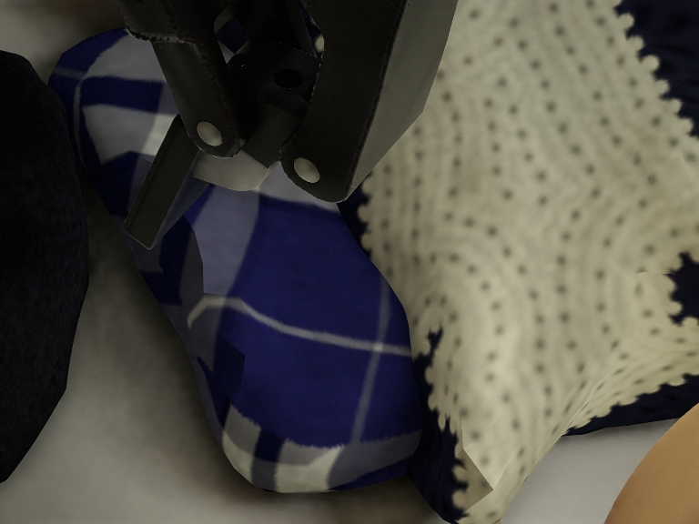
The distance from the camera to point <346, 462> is 51.6 cm.
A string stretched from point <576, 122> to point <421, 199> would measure 3.5 cm.
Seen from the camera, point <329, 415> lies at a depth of 51.5 cm.
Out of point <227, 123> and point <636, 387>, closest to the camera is point <227, 123>.
